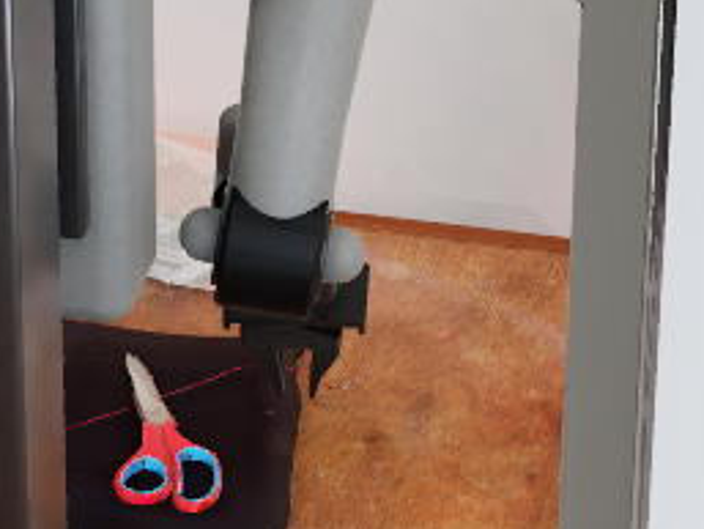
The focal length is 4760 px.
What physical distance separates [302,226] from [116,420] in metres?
0.539

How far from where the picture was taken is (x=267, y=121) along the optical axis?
9.746ft

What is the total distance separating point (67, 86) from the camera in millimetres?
2941

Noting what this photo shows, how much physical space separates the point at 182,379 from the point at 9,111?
0.736 m

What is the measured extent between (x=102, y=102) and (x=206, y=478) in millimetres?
525

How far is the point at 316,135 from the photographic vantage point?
297.2 centimetres

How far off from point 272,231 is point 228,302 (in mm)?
59

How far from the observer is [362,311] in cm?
337.9

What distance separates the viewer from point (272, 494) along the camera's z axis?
133.98 inches

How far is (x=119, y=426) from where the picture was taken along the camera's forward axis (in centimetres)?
347.7

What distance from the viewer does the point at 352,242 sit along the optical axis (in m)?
3.011

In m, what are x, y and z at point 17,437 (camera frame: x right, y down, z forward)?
(-0.207, 0.107, 2.943)

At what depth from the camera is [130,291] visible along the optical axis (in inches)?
120.01

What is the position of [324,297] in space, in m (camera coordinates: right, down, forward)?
(-0.019, 0.023, 3.374)

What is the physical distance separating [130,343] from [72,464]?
0.163 meters

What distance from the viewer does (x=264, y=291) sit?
299.1cm

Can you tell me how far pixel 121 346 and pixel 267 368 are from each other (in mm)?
187

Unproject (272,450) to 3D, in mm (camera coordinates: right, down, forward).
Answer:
(-58, 135, 3450)
